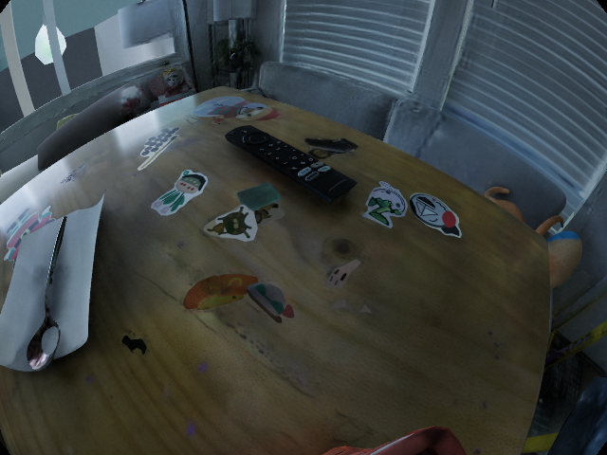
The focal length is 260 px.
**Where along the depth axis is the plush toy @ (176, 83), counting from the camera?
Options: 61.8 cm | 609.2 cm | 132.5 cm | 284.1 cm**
132.5 cm

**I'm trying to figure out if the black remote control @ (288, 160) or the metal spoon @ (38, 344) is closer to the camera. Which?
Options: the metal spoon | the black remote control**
the metal spoon

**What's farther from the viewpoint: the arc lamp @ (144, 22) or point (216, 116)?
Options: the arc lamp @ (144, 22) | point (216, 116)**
the arc lamp @ (144, 22)

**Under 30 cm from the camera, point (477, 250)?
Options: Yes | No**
Yes

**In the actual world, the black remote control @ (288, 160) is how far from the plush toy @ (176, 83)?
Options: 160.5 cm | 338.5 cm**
160.5 cm

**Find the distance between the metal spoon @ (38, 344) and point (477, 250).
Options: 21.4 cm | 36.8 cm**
36.8 cm

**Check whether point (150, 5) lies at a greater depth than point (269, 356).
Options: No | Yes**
Yes

